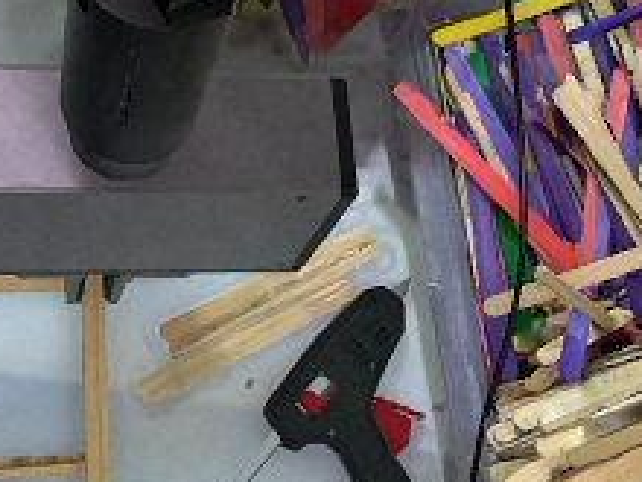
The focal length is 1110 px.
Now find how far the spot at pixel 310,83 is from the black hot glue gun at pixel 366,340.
approximately 20.6 centimetres
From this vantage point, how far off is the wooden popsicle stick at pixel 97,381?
approximately 49.9 centimetres
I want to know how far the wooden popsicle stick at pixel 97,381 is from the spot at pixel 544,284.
approximately 21.1 centimetres
